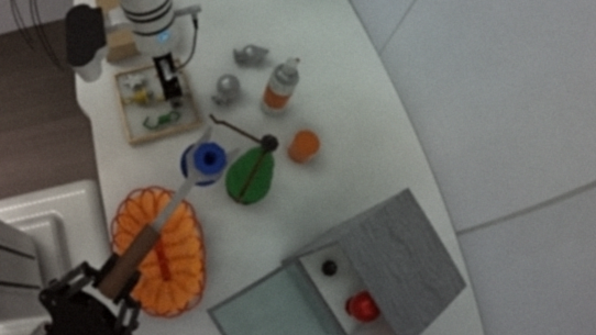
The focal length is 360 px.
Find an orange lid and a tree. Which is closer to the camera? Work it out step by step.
Orange lid: pixel (308, 142), depth: about 56.1 cm
Tree: pixel (257, 174), depth: about 43.6 cm
Comparison: 43.6 < 56.1
Answer: tree
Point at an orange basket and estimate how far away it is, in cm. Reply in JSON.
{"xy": [184, 283], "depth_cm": 47.8}
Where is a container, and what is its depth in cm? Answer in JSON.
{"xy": [278, 101], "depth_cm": 56.4}
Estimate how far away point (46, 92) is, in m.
1.333
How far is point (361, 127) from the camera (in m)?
0.639
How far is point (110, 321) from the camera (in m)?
0.277
